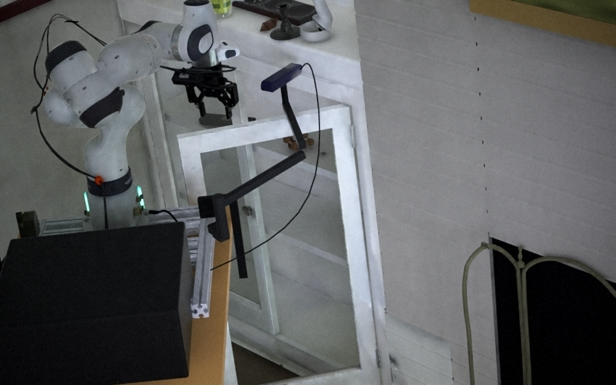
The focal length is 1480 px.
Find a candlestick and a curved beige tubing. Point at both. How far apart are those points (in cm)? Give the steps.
Candlestick: at (289, 32), depth ≈ 422.9 cm
Curved beige tubing: at (526, 374), depth ≈ 402.3 cm
Offset across the image ≈ 114.9 cm
Depth offset = 422.9 - 402.3 = 20.6 cm
Total distance = sqrt(offset across the image^2 + depth offset^2) = sqrt(114.9^2 + 20.6^2) = 116.7 cm
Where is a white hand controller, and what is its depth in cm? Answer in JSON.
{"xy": [320, 23], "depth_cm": 416.3}
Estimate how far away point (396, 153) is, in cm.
404.0
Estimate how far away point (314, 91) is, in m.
4.208
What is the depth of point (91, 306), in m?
3.324
